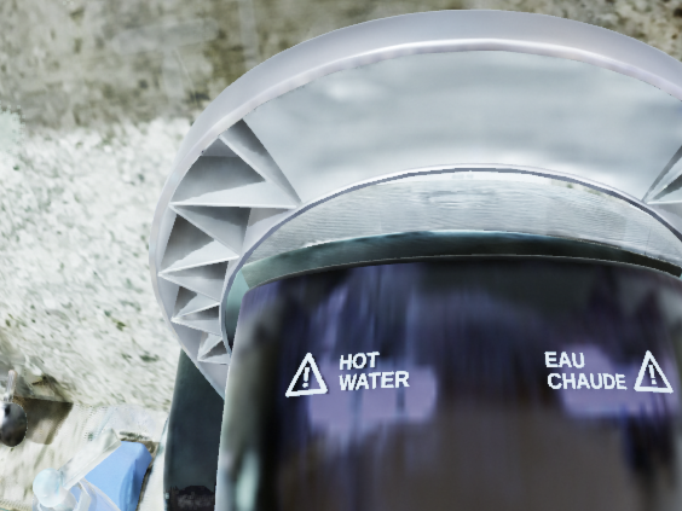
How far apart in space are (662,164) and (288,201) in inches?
2.31

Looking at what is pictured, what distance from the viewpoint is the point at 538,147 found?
3.00 inches

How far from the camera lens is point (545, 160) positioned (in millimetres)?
78

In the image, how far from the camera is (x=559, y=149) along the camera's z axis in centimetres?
7.6

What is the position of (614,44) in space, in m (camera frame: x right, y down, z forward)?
(0.033, -0.028, 0.063)

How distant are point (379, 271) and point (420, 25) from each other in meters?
0.038

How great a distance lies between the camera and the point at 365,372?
78mm

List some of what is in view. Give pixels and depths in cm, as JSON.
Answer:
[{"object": "black coffee maker", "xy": [352, 442], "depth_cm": 7.3}]

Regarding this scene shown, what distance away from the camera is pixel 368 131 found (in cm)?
7.7

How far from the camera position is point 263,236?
0.097m

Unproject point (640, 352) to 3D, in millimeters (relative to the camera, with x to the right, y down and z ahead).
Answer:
(44, 14, 75)

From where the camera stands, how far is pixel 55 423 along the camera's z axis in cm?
56.7

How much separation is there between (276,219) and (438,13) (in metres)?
0.043

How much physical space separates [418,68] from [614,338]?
4.7cm

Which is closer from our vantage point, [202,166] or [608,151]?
[608,151]

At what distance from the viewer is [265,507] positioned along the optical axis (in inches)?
3.05

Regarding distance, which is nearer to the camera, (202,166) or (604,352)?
(604,352)
